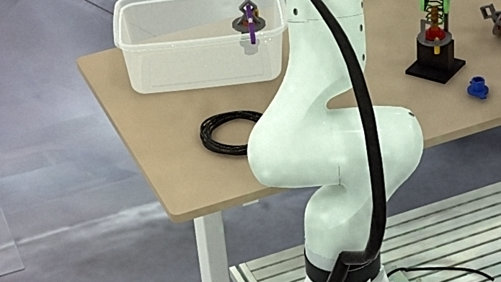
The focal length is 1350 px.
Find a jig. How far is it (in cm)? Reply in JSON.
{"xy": [442, 64], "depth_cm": 252.1}
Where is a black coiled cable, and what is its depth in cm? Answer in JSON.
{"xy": [223, 117], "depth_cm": 244.9}
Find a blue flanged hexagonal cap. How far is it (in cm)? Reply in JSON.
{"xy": [478, 87], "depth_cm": 245.1}
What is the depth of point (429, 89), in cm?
249.6
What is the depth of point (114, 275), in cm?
351.3
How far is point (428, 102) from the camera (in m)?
2.457
